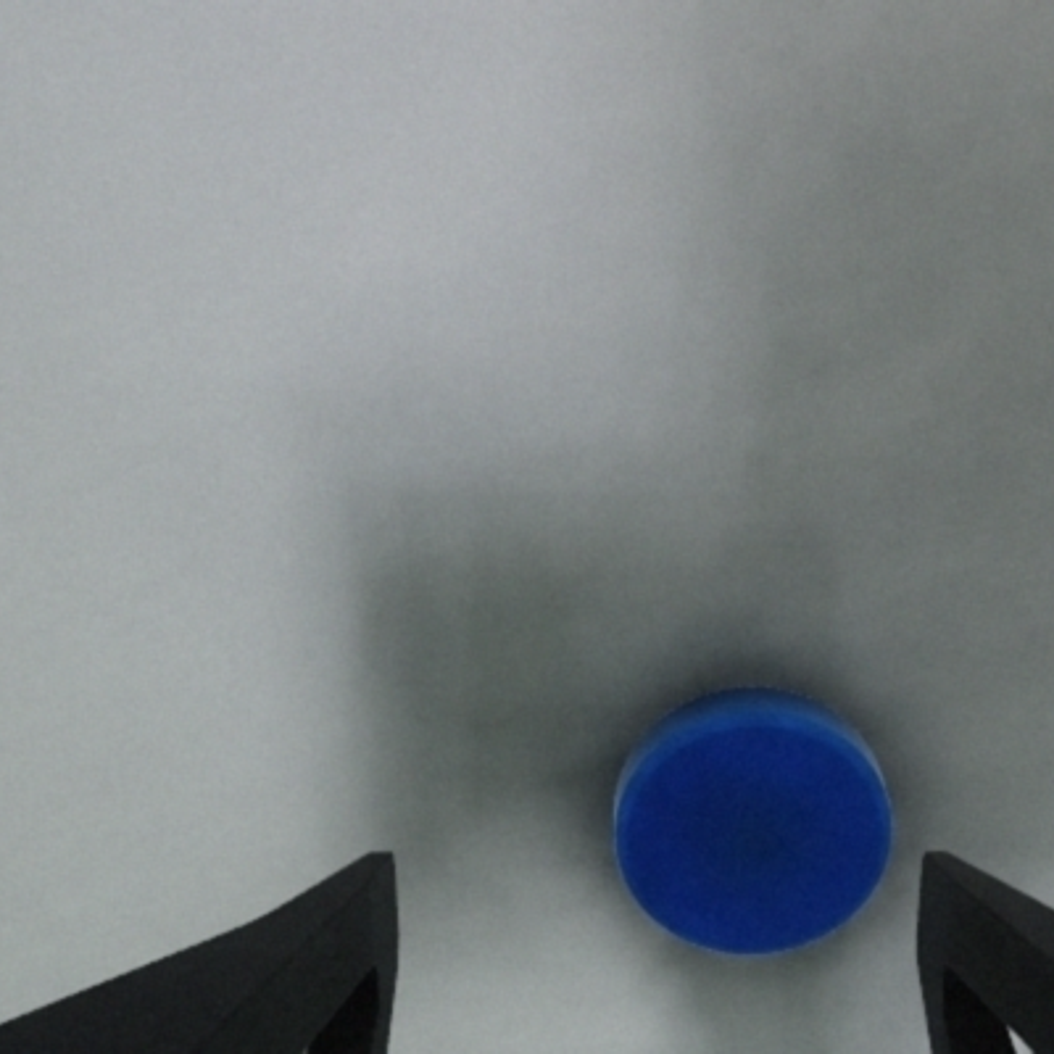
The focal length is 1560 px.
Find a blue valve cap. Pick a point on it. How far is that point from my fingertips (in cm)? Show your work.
Where the fingertips would meet: at (658, 900), depth: about 18.2 cm
Blue valve cap: at (757, 770), depth: about 19.9 cm
Ahead = object depth - fingertip depth = 19.9 - 18.2 = 1.7 cm
Right of the fingertips: about 1.3 cm
Down from the fingertips: about -1.2 cm
Straight-line distance = sqrt(ahead^2 + right^2 + down^2) = sqrt(1.7^2 + 1.3^2 + (-1.2)^2) = 2.5 cm
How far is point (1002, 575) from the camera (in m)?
0.200
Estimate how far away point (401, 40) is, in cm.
17.7
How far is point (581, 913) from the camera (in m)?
0.217
